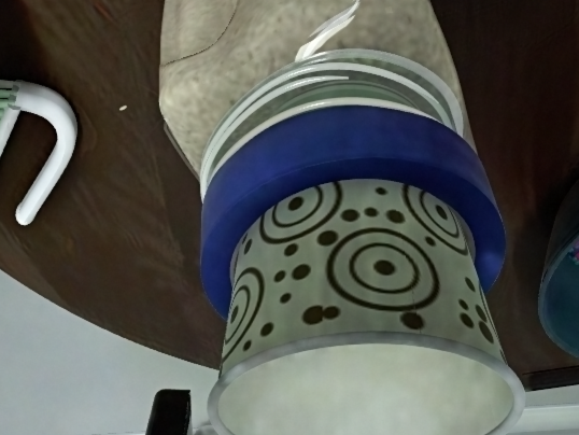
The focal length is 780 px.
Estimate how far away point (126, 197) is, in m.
0.471
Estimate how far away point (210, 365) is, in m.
0.603
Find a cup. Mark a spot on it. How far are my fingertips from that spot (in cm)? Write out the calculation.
Where the fingertips would meet: at (401, 407), depth ≈ 16.4 cm
Cup: at (397, 290), depth ≈ 19.6 cm
Forward = object depth - fingertip depth = 19.6 - 16.4 = 3.2 cm
Right of the fingertips ≈ 0.6 cm
Down from the fingertips ≈ -2.3 cm
Straight-line distance = √(forward² + right² + down²) = √(3.2² + 0.6² + (-2.3)²) = 4.0 cm
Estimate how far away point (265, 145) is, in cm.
23.5
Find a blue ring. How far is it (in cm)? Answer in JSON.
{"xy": [277, 158], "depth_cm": 22.8}
